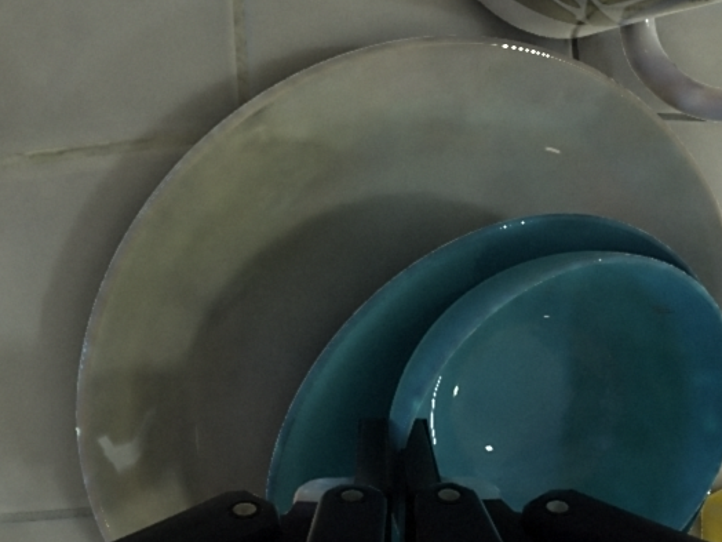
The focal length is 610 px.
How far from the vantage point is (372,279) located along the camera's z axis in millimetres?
179

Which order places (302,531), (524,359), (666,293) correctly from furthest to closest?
(524,359)
(666,293)
(302,531)

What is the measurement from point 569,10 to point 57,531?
0.226 meters

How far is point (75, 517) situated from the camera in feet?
0.574

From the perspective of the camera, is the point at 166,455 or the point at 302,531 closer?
the point at 302,531

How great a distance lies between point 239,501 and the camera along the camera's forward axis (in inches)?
3.93

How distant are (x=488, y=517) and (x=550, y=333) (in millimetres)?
99

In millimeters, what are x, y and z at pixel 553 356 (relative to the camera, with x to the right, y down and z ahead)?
(61, 27, 187)

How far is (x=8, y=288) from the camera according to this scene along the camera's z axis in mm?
159

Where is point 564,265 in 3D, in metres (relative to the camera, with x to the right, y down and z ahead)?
(0.044, -0.001, 0.127)

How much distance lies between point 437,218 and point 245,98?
0.217 feet

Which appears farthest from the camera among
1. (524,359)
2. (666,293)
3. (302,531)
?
(524,359)

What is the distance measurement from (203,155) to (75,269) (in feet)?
0.195

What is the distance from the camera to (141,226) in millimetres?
135

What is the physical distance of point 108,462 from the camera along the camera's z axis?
0.477 feet

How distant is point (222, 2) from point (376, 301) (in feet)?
0.323

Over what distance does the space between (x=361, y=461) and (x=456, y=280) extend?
6.1 cm

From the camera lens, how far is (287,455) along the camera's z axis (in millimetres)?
136

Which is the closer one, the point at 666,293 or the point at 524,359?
the point at 666,293

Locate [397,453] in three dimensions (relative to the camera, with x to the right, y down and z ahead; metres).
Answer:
(0.008, 0.039, 0.129)

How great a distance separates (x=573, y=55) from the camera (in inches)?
7.57

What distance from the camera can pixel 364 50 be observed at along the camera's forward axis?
14.1 centimetres
